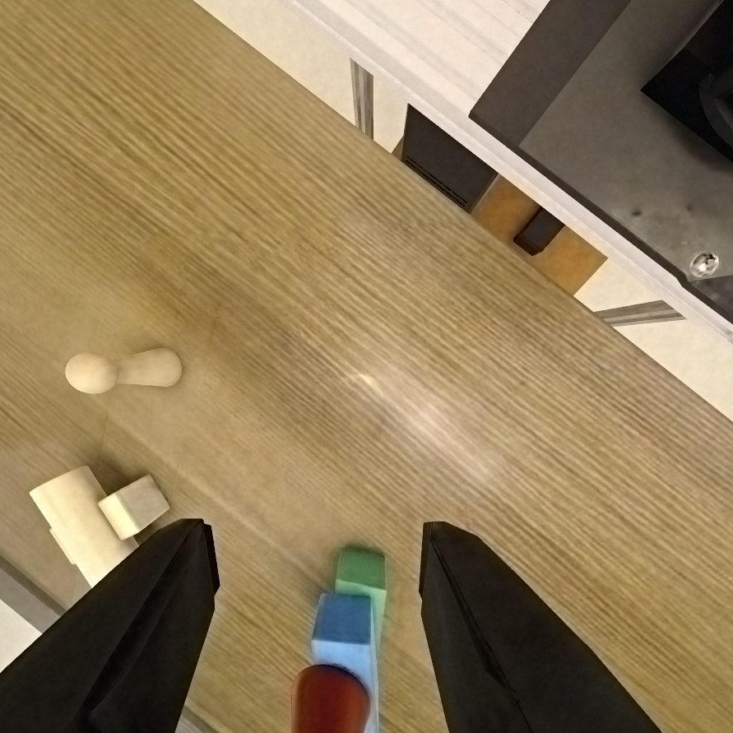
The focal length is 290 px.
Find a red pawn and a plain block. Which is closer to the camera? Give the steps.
Red pawn: at (340, 730), depth ≈ 12.2 cm
Plain block: at (137, 509), depth ≈ 18.6 cm
Depths: 12.2 < 18.6
Answer: red pawn
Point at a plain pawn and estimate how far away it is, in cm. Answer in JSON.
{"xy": [91, 375], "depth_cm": 13.5}
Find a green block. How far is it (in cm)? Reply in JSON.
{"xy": [367, 568], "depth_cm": 17.7}
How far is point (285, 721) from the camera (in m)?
0.228
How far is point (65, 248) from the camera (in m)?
0.188
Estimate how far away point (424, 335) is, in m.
0.166
